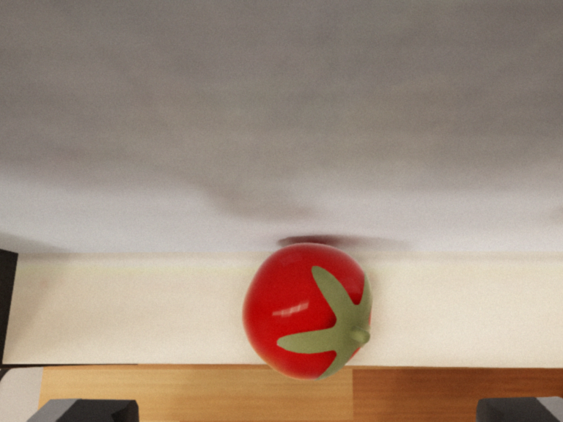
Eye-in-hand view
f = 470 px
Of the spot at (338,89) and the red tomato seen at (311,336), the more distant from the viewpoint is the red tomato seen at (311,336).
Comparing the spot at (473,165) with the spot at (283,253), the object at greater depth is the spot at (283,253).
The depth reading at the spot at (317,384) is 28.8 cm.
